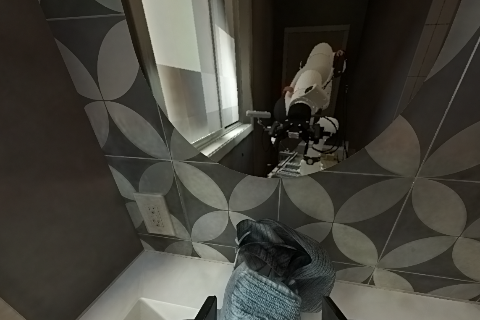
To center on the spot at [408, 276], the arm must translate right.
Seen from the wrist camera, the blue grey towel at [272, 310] is offset from the fingertips by 0.008 meters to the right.
From the lens, the blue grey towel is about 0.221 meters away.
To center the spot at [320, 48] on the tool axis, the gripper moves 0.069 meters to the right and 0.283 meters up.
Pointing the fingers straight at the spot at [400, 106] calls for a shift of 0.182 meters to the right and 0.217 meters up.
